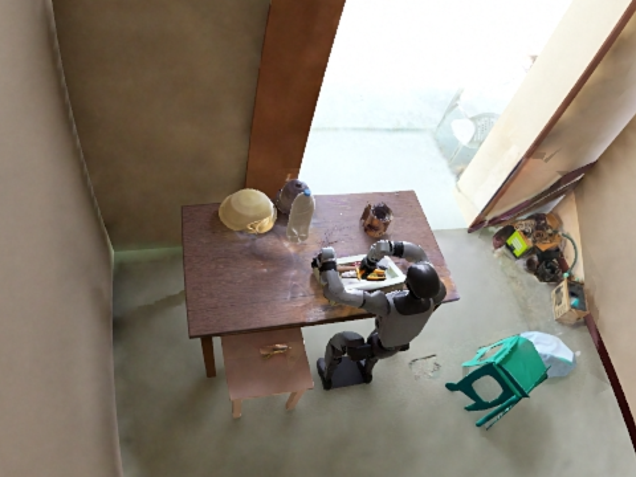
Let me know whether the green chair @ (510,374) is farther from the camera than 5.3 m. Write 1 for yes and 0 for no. 0
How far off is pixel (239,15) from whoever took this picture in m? Roughly 1.57 m from the viewpoint.
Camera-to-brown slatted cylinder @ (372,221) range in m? Maybe 2.09 m.
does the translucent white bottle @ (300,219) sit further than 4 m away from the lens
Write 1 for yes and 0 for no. 0
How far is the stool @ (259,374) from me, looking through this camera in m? It's about 1.89 m away.
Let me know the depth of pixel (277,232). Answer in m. 2.08 m, roughly.
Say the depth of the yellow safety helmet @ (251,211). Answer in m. 1.95 m.
